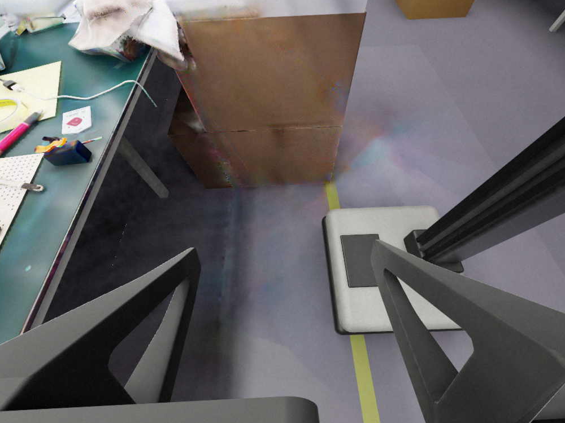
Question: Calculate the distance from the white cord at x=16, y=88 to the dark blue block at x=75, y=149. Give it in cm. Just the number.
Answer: 31

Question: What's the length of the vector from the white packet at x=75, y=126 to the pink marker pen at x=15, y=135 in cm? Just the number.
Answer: 10

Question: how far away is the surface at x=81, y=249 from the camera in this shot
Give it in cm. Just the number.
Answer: 112

